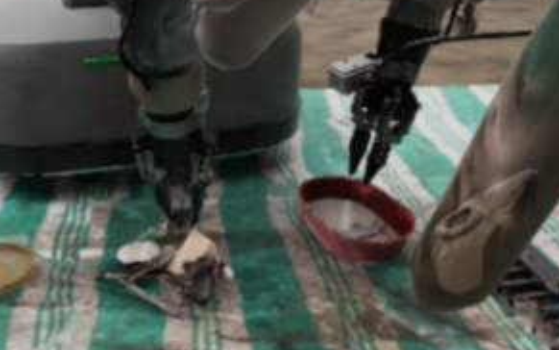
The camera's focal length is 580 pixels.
* **greater camera distance (pixel (x=358, y=85), pixel (x=102, y=160)):** pixel (x=102, y=160)
* **lens-to-pixel (x=6, y=52) distance:** 78.1 centimeters
* **sensor-to-pixel (x=379, y=262) distance:** 76.6 centimeters
